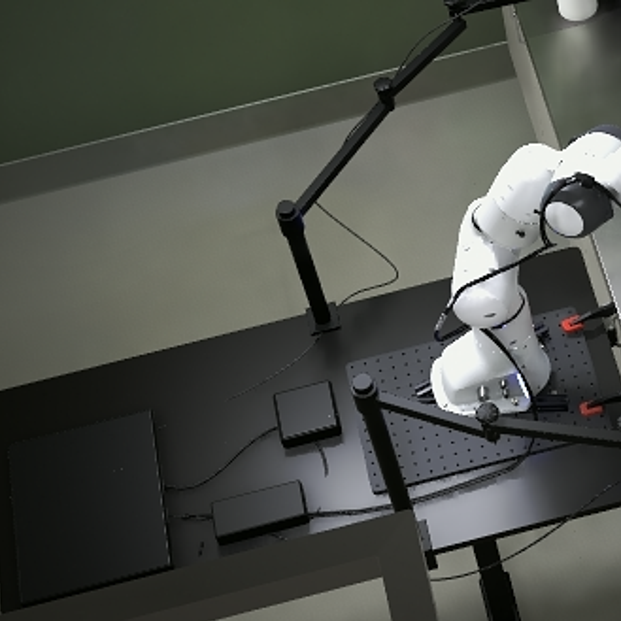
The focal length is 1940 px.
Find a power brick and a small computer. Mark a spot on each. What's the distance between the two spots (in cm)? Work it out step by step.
Power brick: pixel (250, 516), depth ≈ 351.1 cm
Small computer: pixel (318, 399), depth ≈ 365.0 cm
Difference in the image plane ≈ 23.3 cm
Depth difference = 365.0 - 351.1 = 13.9 cm
Total distance = sqrt(difference in the image plane^2 + depth difference^2) = sqrt(23.3^2 + 13.9^2) = 27.1 cm
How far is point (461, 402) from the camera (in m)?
3.58
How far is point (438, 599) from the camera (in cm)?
441.4
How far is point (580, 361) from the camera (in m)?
3.67
